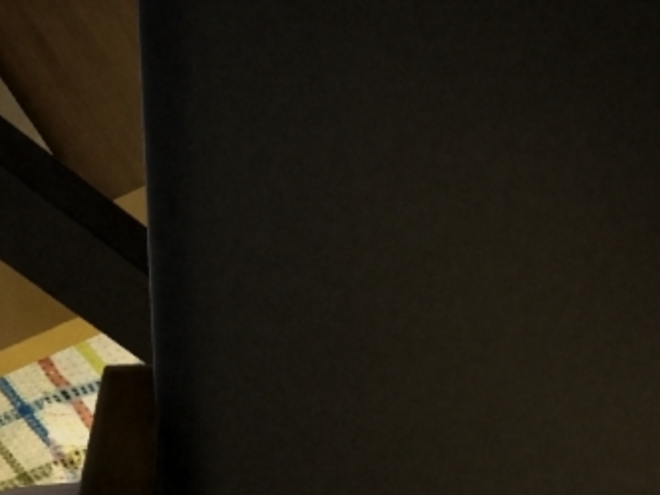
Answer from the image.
Depth reading at the spot at x=507, y=452 (centimeters)? Roughly is fine. Number only.
15

Between the spot at x=643, y=52 and the spot at x=259, y=432, which is further from where the shot was taken?
spot at x=259, y=432

What is the depth value of the spot at x=583, y=173 (centimeters)? Roughly is fine. Number only.
13

Camera distance of the spot at x=557, y=96 (centimeters)? Roughly is fine. Number only.
12

